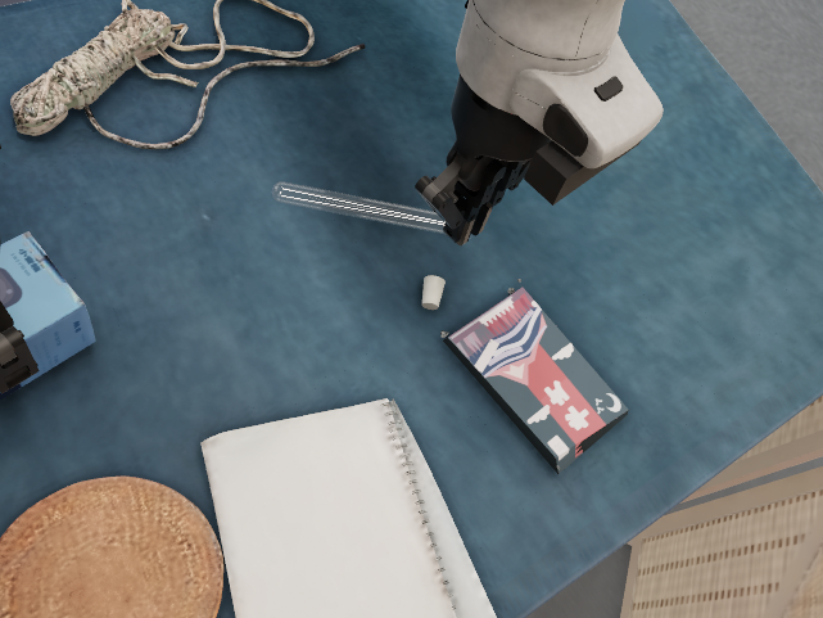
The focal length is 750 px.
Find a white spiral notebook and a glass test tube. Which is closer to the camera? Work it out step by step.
White spiral notebook: pixel (355, 500), depth: about 58.0 cm
Glass test tube: pixel (393, 211), depth: about 70.5 cm
Compare the depths: 58.0 < 70.5
Answer: white spiral notebook
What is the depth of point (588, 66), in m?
0.43
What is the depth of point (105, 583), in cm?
51.6
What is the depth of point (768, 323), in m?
0.81
